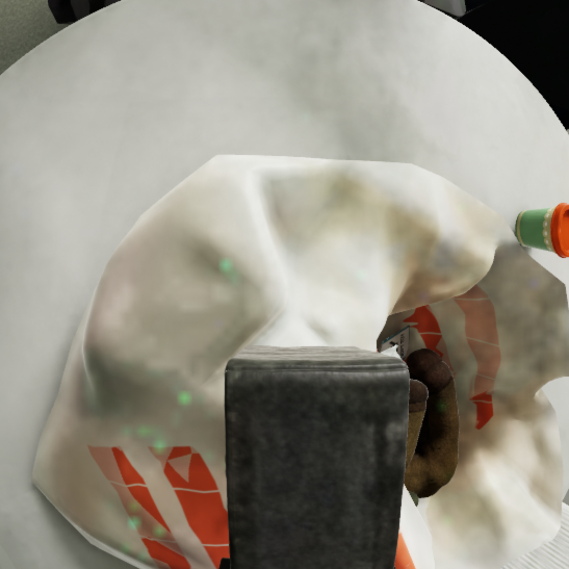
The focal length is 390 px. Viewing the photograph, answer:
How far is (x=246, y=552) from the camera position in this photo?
0.192ft

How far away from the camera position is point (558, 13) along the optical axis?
1.357 feet

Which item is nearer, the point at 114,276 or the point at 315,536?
the point at 315,536

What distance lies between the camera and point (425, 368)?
0.281 m

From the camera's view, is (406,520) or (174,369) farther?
(406,520)

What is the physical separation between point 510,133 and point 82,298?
1.293ft

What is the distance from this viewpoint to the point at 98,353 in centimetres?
16.7

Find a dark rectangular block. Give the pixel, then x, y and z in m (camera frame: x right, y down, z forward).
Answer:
(309, 512), at (0.004, 0.039, 0.060)

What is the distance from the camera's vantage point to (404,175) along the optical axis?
198 millimetres

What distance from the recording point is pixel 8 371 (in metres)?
0.210

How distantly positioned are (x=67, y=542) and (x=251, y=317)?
26.0 centimetres

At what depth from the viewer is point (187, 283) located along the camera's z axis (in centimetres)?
15.8

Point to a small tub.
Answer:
[531,236]

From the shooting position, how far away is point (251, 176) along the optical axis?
16.2cm

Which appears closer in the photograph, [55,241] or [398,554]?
[398,554]

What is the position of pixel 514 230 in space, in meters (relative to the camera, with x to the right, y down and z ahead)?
(0.225, -0.056, 0.340)

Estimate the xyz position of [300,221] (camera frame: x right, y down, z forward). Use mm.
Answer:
(8, -31, 190)

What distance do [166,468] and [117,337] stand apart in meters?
0.070

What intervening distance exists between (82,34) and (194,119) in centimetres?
10.0
